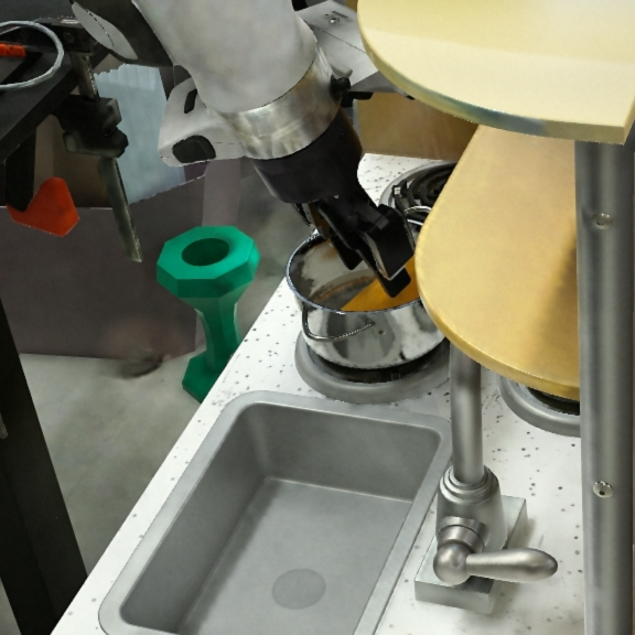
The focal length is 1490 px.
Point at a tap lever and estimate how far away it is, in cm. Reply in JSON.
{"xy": [455, 548], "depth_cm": 92.5}
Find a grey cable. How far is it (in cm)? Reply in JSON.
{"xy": [28, 84], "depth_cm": 124.6}
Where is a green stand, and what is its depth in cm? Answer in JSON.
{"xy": [196, 265], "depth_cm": 200.0}
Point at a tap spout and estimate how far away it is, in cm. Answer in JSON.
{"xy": [463, 445], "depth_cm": 91.9}
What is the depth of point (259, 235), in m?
2.36
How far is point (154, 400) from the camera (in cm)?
206.0
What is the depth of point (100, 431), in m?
2.02
